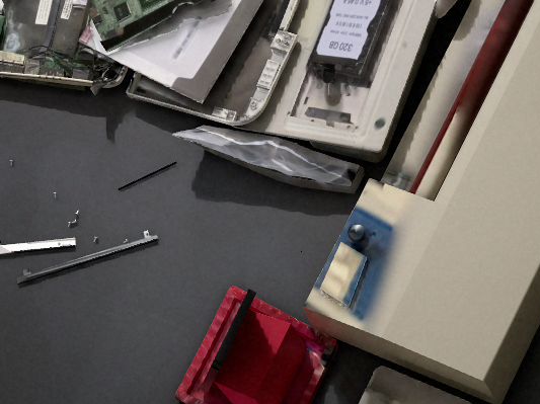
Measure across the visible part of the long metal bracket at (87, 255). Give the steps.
Real span ~ 14.1 cm
Edges: (17, 278), (156, 234)
Apparent span = sqrt((156 - 17)**2 + (278 - 234)**2) = 146 px
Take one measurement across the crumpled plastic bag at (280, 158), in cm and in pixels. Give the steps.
Real span ~ 17.0 cm
Edges: (194, 128), (357, 186)
Apparent span = sqrt((357 - 194)**2 + (186 - 128)**2) = 173 px
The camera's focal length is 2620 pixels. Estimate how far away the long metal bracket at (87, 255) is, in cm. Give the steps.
Distance = focal length * real span / apparent span = 2620 * 14.1 / 146 = 253.0 cm
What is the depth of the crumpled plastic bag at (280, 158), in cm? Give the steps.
Distance = focal length * real span / apparent span = 2620 * 17.0 / 173 = 257.5 cm
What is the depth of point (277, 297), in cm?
245.4
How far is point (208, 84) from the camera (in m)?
2.494
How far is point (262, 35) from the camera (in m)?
2.517
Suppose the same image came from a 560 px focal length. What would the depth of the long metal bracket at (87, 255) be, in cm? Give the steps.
Distance = focal length * real span / apparent span = 560 * 14.1 / 146 = 54.1 cm
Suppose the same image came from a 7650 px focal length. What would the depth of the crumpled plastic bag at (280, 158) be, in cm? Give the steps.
Distance = focal length * real span / apparent span = 7650 * 17.0 / 173 = 751.7 cm
